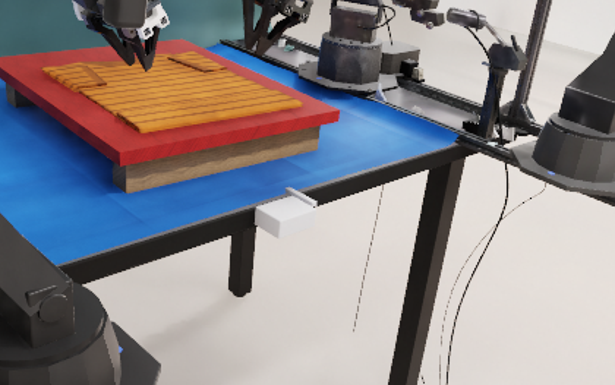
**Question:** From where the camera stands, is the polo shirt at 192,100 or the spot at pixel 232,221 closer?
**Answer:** The spot at pixel 232,221

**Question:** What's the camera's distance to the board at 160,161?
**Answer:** 103.6 cm

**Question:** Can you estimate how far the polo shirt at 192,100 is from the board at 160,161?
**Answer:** 16.5 cm

